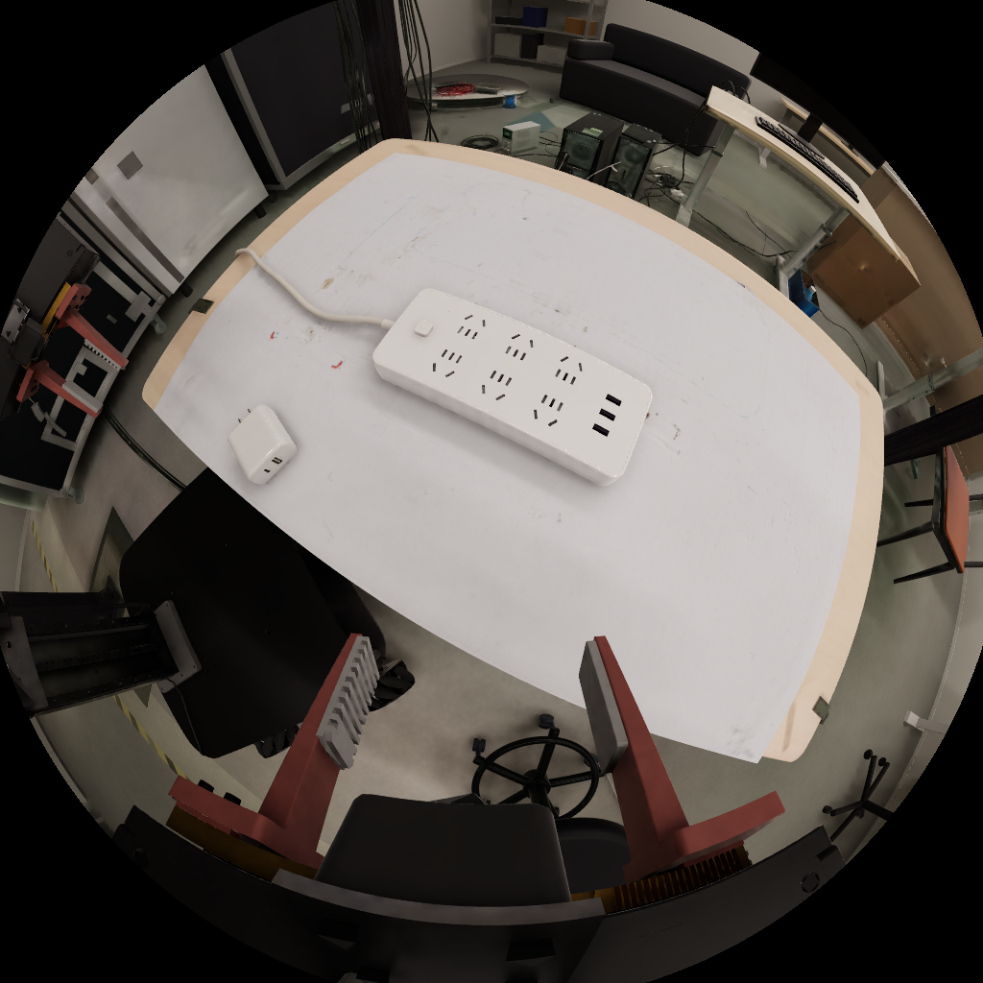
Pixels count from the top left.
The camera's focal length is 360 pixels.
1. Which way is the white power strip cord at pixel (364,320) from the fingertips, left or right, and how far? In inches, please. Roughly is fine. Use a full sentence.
The horizontal offset in the image from the tool tip to the white power strip cord at pixel (364,320) is 4 in left.
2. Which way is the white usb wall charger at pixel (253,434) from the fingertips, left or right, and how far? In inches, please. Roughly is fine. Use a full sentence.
The horizontal offset in the image from the tool tip to the white usb wall charger at pixel (253,434) is 7 in left.
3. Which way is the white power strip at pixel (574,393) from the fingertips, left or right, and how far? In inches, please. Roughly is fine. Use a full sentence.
The horizontal offset in the image from the tool tip to the white power strip at pixel (574,393) is 3 in right.
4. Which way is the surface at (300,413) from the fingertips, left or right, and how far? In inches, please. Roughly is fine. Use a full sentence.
The horizontal offset in the image from the tool tip to the surface at (300,413) is 6 in left.
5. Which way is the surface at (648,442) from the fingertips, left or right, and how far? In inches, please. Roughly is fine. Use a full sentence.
The horizontal offset in the image from the tool tip to the surface at (648,442) is 5 in right.
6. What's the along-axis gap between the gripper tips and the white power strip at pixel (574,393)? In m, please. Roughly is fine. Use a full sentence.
The forward offset of the white power strip at pixel (574,393) from the gripper's fingertips along the tool axis is 0.18 m.
